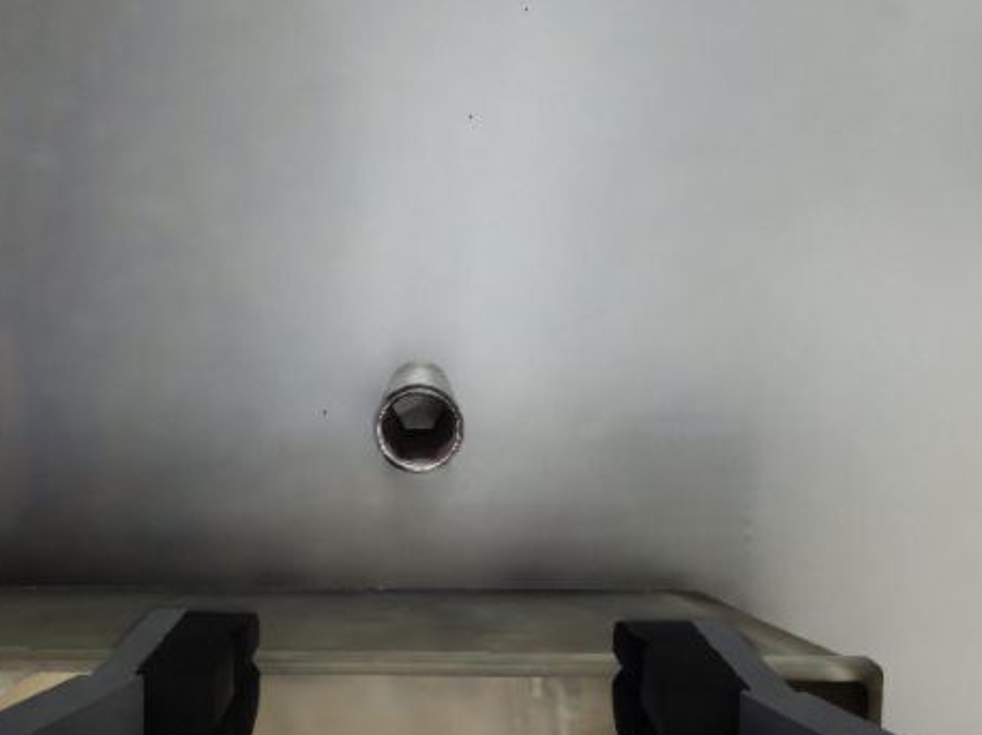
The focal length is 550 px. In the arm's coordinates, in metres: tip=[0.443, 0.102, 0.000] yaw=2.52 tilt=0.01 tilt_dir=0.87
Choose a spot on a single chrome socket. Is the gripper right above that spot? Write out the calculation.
Single chrome socket: at (419, 418)
Going straight down, the gripper lands at: (431, 494)
Offset right in the image ~ -0.003 m
Offset up in the image ~ 0.026 m
Image right, in the arm's axes = (cos(yaw), sin(yaw)) = (cos(2.52), sin(2.52)) = (-0.813, 0.582)
Image up, in the arm's axes = (-sin(yaw), cos(yaw)) = (-0.582, -0.813)
Move = offset right * image right + offset up * image up = -0.003 * (-0.813, 0.582) + 0.026 * (-0.582, -0.813) = (-0.013, -0.023) m
Target = tip + move = (0.443, 0.102) + (-0.013, -0.023) = (0.430, 0.079) m
Length of the move = sqrt((-0.013)**2 + (-0.023)**2) = 0.026 m
Lined up (within 0.02 m)? 0.026 >= 0.02, so no
